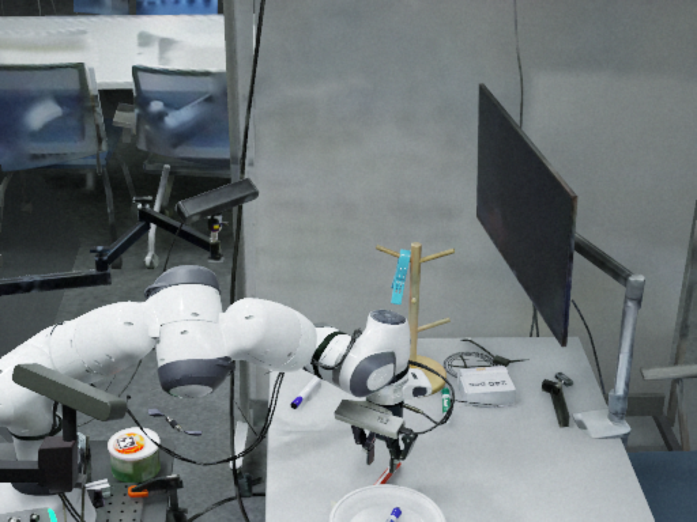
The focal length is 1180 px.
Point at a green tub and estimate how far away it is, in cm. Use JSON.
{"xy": [130, 466], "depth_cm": 236.1}
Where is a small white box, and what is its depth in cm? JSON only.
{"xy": [498, 381], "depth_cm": 266.9}
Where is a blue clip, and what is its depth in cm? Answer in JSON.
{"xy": [402, 265], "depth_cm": 258.7}
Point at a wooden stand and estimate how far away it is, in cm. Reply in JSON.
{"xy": [415, 269], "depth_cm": 259.5}
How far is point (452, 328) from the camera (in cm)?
353.9
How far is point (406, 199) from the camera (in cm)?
333.1
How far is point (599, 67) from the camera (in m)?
3.17
